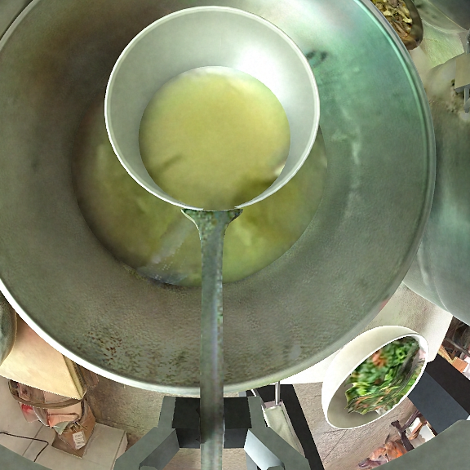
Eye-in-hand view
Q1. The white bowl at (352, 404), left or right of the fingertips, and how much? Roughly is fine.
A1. Maybe 16 centimetres right.

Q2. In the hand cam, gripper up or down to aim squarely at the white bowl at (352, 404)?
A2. It has to go down to point at the white bowl at (352, 404).

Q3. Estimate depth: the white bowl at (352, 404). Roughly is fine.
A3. Maybe 20 centimetres.

